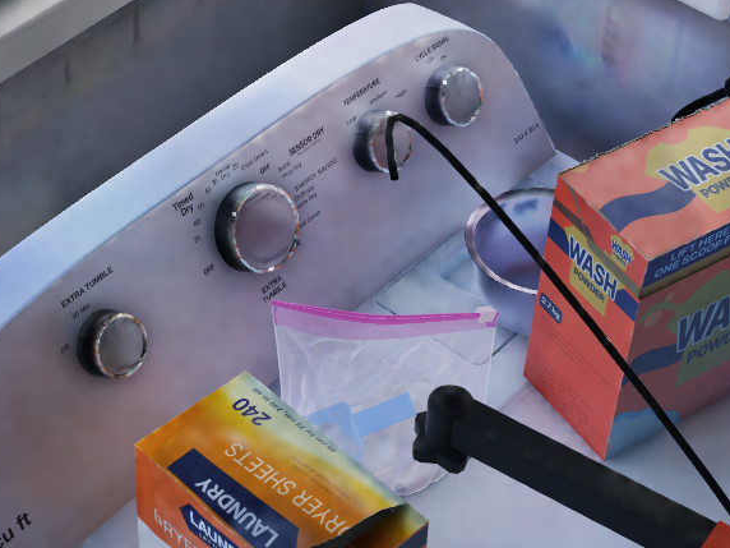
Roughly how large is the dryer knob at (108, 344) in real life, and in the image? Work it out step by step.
Actual span ≈ 5.2 cm
Endpoints: (76, 344), (146, 344)
Apparent span = 146 − 76 = 70 px
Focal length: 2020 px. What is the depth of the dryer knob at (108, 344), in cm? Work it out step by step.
Distance = focal length × actual span ÷ apparent span = 2020 × 5.2 ÷ 70 = 150.1 cm
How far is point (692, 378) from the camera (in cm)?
154.1
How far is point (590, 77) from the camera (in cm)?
194.4
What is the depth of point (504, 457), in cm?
101.5
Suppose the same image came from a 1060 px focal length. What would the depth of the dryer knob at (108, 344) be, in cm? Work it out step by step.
Distance = focal length × actual span ÷ apparent span = 1060 × 5.2 ÷ 70 = 78.7 cm
